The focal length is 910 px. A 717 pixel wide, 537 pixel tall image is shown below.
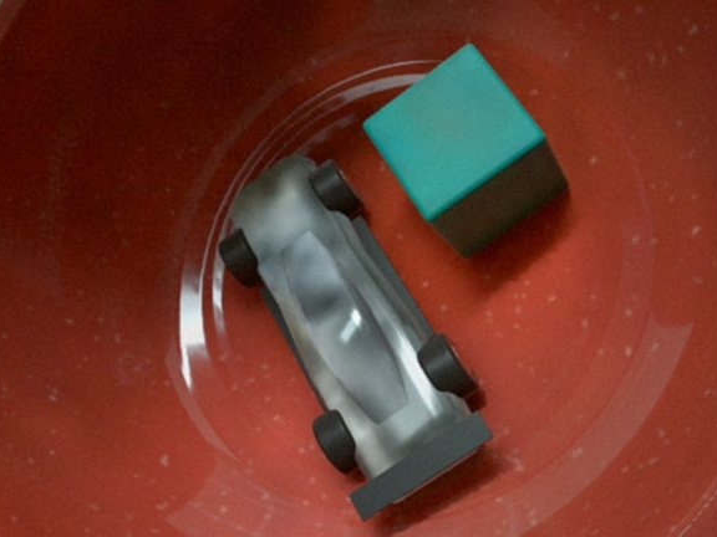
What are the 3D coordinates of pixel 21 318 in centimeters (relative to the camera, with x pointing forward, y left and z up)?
(18.3, 6.9, -1.0)

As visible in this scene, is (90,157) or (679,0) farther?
(90,157)

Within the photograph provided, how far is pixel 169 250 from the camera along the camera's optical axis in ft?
0.673

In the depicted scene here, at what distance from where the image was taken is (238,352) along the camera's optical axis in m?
0.196

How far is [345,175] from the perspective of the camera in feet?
0.622

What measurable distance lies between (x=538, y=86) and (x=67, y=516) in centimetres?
12.2

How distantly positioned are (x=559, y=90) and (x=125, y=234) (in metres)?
0.098

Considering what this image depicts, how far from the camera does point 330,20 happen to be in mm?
201

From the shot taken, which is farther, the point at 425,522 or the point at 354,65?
the point at 354,65

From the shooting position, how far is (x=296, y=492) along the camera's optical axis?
0.587ft

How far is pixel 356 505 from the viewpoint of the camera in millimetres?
163

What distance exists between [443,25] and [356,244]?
51mm

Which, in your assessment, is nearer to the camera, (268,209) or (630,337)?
(630,337)

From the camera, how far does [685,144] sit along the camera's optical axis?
0.531 ft

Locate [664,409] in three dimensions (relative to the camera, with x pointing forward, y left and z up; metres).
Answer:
(0.149, -0.049, -0.023)

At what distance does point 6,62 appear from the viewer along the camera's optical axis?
180 mm

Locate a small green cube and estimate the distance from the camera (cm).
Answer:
(459, 151), 16.2 cm

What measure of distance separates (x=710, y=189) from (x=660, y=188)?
1.2 centimetres
